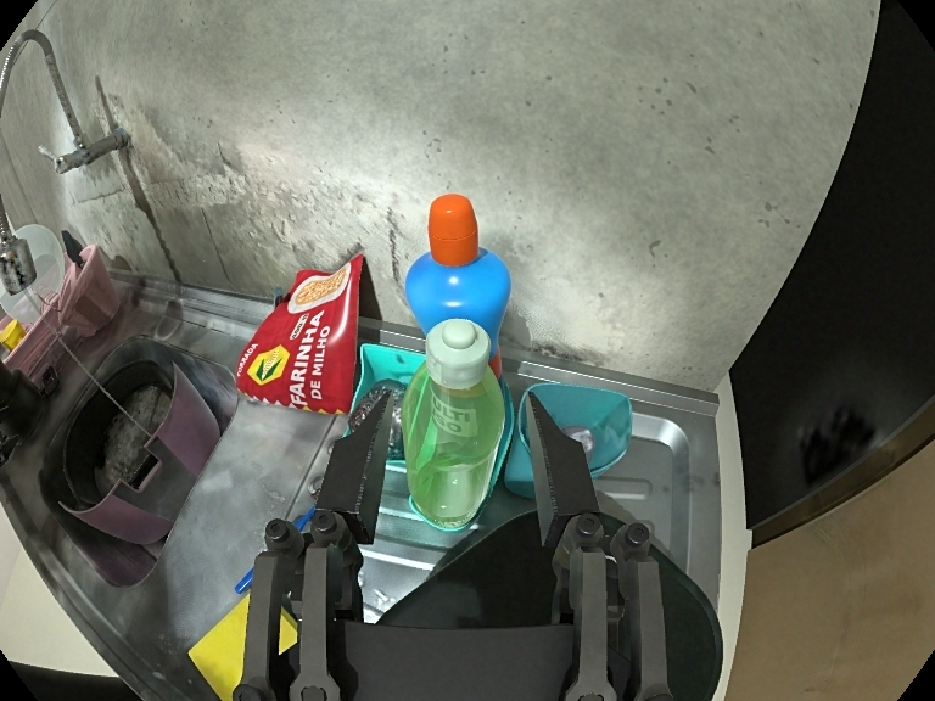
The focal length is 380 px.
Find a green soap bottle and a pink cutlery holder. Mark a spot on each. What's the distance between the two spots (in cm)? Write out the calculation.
Green soap bottle: at (446, 431), depth ≈ 18.1 cm
Pink cutlery holder: at (91, 293), depth ≈ 45.6 cm
Difference in the image plane ≈ 69.7 cm
Depth difference = 45.6 - 18.1 = 27.5 cm
Distance = √(difference in the image plane² + depth difference²) = √(69.7² + 27.5²) = 74.9 cm
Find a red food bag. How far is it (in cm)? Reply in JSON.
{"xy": [283, 363], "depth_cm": 39.5}
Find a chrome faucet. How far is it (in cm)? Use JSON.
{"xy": [93, 152], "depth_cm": 28.8}
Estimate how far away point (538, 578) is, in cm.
19.8
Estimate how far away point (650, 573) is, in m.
0.069
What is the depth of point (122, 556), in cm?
34.2
